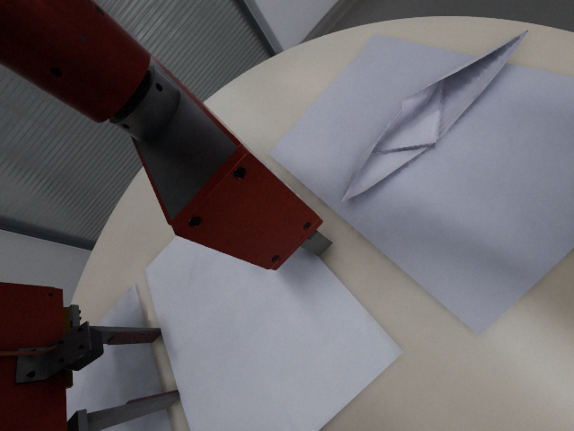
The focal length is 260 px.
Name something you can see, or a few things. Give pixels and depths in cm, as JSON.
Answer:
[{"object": "white folded paper boat", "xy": [422, 116], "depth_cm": 25.5}]

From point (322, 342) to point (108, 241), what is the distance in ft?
1.478

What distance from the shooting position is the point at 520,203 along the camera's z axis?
199 mm

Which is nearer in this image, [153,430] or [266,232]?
[266,232]

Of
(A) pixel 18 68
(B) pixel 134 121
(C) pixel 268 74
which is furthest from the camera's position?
(C) pixel 268 74

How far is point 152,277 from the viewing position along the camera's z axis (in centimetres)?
37.6

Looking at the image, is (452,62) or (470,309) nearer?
(470,309)

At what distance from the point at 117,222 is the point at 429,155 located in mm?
527

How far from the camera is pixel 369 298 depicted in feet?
0.753

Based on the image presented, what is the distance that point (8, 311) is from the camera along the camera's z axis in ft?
0.713

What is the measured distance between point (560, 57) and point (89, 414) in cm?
48.9

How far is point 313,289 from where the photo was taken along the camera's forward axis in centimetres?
25.2

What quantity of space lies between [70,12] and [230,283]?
25.7 centimetres

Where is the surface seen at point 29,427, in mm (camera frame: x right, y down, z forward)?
(-170, 140, 174)

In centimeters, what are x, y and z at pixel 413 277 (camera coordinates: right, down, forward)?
(10.4, 5.1, 21.7)

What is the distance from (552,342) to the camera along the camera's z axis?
16.6cm

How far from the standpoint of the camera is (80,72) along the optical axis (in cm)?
10.3

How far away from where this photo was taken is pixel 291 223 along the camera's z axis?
0.136 meters
